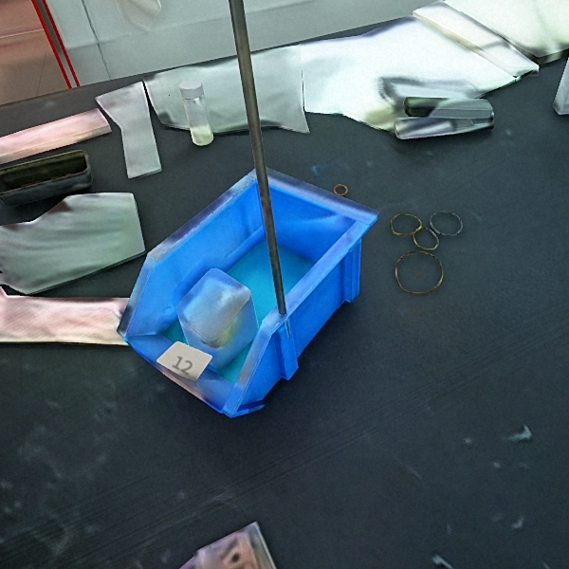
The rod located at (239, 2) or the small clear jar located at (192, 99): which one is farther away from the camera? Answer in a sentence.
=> The more distant is the small clear jar.
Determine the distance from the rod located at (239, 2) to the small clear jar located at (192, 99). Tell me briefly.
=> Roughly 43.1 cm in a straight line.
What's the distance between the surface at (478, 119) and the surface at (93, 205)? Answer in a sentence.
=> That's roughly 45.5 cm.
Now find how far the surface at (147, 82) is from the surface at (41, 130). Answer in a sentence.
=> I get 17.3 cm.
